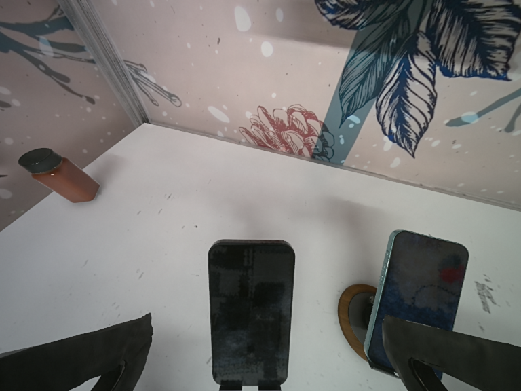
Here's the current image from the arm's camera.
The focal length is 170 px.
breadth of the black phone near (260, 272)	0.071 metres
lens-to-reddish-brown spice jar near (82, 183) distance	0.317 metres
3D distance between the black phone near (260, 272) and the reddish-brown spice jar near (82, 183)	0.395 metres
